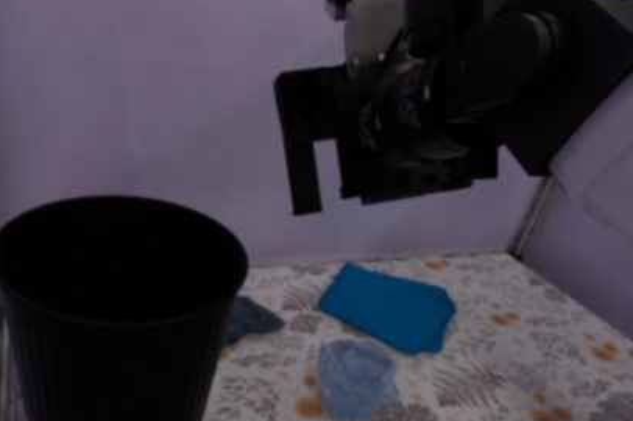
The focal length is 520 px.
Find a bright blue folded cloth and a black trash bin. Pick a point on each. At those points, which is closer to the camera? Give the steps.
Bright blue folded cloth: pixel (421, 325), depth: about 93.0 cm
Black trash bin: pixel (137, 281), depth: about 63.9 cm
Comparison: 63.9 < 93.0
Closer to the camera: black trash bin
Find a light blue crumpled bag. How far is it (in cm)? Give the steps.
Pixel: (373, 375)
Edges: (321, 386), (394, 377)
Size in the image = sqrt((394 - 321)^2 + (386 - 377)^2) = 74 px
True size: about 10.1 cm
Distance = focal length * true size / size in the image = 520 * 10.1 / 74 = 71.0 cm
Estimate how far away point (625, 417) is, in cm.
82.0
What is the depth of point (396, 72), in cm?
36.6
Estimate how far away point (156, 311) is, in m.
0.654
